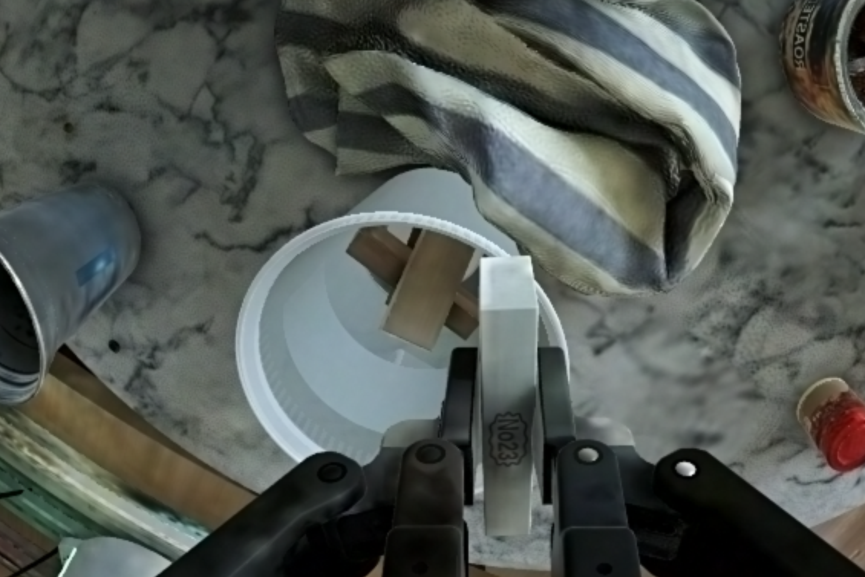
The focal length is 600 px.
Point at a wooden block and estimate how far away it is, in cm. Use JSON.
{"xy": [504, 392], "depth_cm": 13.6}
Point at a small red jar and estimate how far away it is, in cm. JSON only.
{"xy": [810, 415], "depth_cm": 35.3}
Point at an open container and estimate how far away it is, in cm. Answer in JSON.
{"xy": [829, 95], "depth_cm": 24.9}
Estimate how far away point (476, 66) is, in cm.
23.6
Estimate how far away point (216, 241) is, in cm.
32.2
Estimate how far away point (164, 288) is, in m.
0.333
